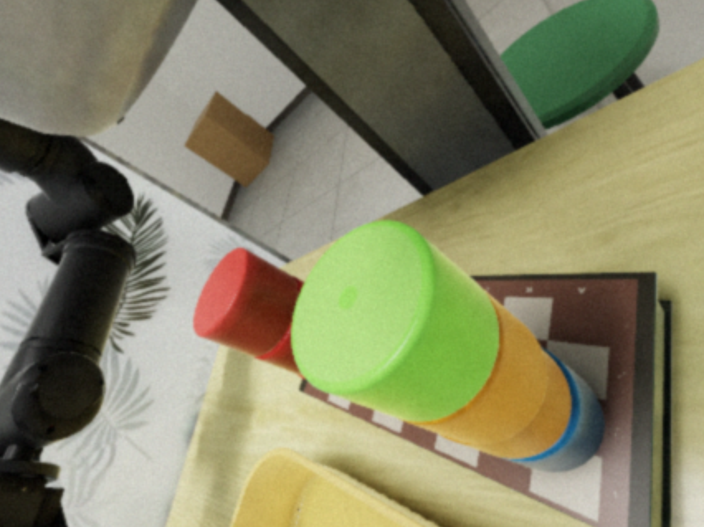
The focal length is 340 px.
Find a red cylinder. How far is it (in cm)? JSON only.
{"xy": [248, 294], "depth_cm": 16.9}
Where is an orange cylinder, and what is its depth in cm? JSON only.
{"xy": [503, 418], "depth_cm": 10.6}
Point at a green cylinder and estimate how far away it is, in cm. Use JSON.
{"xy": [412, 303], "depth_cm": 8.1}
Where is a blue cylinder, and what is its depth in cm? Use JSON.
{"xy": [567, 455], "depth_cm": 14.0}
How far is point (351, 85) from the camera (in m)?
0.359
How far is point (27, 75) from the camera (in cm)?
14.2
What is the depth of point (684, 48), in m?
0.946
